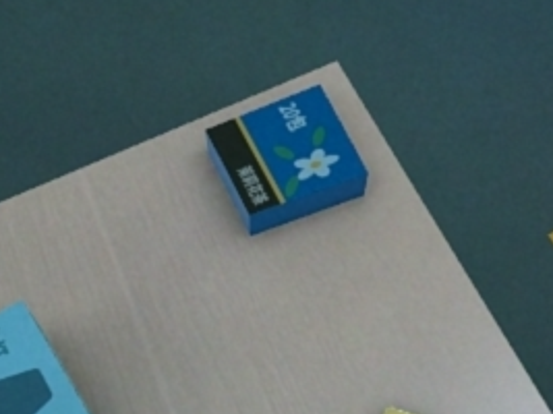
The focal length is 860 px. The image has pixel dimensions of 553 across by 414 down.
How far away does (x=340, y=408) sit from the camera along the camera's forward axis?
0.848 meters

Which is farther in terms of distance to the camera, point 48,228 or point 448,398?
point 48,228

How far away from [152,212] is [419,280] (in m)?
0.296

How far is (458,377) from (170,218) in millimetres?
344

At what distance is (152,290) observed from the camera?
0.905m

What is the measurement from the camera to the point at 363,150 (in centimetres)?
98.4

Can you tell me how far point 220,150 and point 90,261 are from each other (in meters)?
0.177

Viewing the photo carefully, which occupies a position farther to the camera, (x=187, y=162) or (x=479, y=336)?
(x=187, y=162)

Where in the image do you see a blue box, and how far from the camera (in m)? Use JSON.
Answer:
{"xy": [293, 158], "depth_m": 0.919}

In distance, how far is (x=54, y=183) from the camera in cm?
96.4

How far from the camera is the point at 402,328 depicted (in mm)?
885

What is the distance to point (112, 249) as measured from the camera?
36.49 inches

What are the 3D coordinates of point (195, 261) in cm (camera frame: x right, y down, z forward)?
(-8.3, 5.7, 92.0)

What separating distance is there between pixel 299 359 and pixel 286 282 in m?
0.082

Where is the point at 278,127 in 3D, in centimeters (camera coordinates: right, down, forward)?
(0.3, -8.7, 93.7)

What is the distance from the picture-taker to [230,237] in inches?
36.74

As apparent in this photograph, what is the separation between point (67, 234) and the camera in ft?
3.067

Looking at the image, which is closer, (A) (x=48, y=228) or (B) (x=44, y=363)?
(B) (x=44, y=363)
